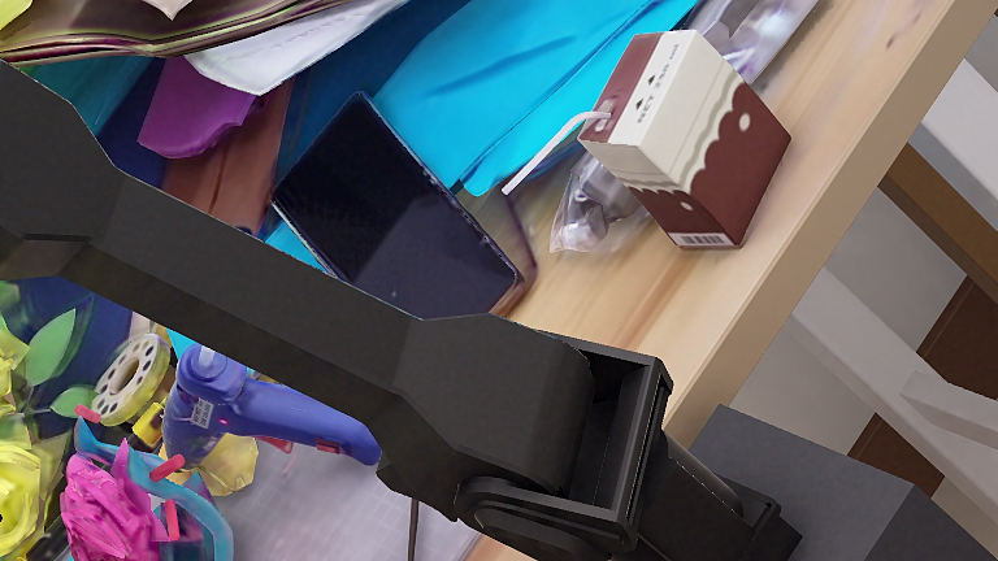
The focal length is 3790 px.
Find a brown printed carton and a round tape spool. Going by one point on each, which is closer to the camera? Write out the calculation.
Brown printed carton: at (675, 99), depth ≈ 174.2 cm
Round tape spool: at (147, 368), depth ≈ 198.9 cm
Compare the depths: 174.2 < 198.9
Closer: brown printed carton
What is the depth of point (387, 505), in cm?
183.3
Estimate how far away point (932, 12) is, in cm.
177.8
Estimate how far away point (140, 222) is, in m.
1.53
